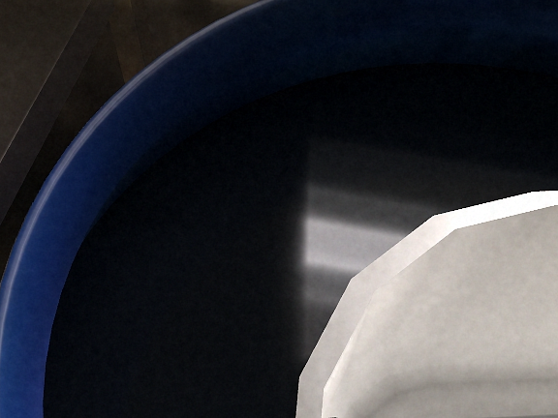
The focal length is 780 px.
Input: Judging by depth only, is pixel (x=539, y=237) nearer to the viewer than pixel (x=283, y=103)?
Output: yep
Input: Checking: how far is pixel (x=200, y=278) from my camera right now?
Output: 48.4 cm
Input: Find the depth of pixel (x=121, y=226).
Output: 50.9 cm
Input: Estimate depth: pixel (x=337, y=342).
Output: 8.7 cm
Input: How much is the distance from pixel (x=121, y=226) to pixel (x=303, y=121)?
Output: 15.0 cm
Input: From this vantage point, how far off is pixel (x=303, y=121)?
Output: 56.1 cm
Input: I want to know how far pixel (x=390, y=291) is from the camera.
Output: 9.8 cm
